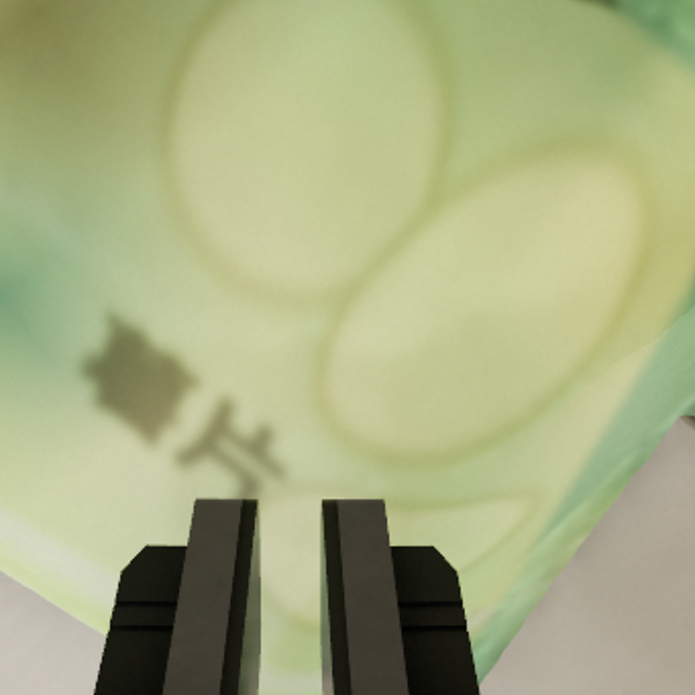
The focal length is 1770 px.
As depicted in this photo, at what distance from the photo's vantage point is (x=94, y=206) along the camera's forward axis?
21.7cm

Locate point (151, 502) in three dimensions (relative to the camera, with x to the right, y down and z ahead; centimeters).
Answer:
(-2.5, 2.0, 23.2)

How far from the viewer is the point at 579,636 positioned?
25.9cm

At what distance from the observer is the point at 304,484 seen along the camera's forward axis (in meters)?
0.226

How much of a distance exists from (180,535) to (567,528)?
0.055m

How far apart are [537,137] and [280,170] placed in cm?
3.2

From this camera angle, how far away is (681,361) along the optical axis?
0.232 metres

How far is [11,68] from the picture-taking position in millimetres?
214

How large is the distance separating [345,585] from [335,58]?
0.073 meters

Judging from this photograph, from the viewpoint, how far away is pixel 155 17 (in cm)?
21.5

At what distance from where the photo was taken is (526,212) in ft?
0.724

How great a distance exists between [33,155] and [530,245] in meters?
0.063

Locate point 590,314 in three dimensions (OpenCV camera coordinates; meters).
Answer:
(0.030, -0.004, 0.222)

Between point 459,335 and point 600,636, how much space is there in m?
0.061

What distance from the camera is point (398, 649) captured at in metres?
0.164

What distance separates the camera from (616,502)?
24.8 cm

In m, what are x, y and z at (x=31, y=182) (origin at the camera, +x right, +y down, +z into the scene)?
(-0.039, -0.020, 0.216)

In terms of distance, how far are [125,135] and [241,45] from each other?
18mm
